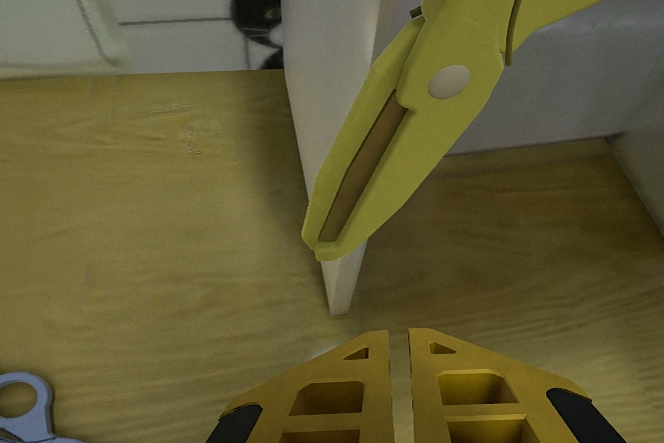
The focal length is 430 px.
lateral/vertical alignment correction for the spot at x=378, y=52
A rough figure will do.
left by 0 centimetres, up by 5 centimetres
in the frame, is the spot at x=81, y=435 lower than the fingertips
yes
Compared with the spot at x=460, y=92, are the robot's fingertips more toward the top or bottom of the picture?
bottom
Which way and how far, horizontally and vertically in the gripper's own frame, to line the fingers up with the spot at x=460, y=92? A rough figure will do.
right by 1 centimetre, up by 5 centimetres
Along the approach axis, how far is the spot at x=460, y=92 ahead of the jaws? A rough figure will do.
1 centimetre
